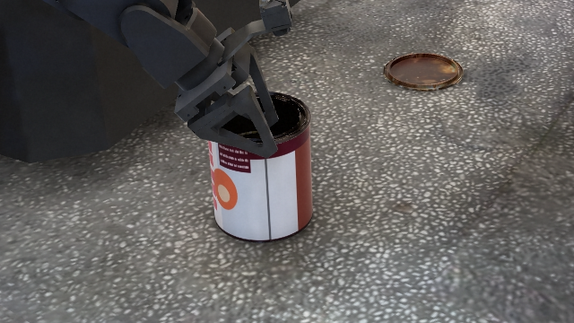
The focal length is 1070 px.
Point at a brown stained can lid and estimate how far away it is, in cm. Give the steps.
Position in the image: (410, 66)
Opposite edges: (383, 72), (463, 72)
Span in pixels = 463 − 383 = 80 px
Actual span ≈ 10.7 cm
Depth = focal length × actual span ÷ span in pixels = 1070 × 10.7 ÷ 80 = 143.1 cm
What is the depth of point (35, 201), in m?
1.214
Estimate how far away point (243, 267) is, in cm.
109.1
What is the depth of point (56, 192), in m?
1.227
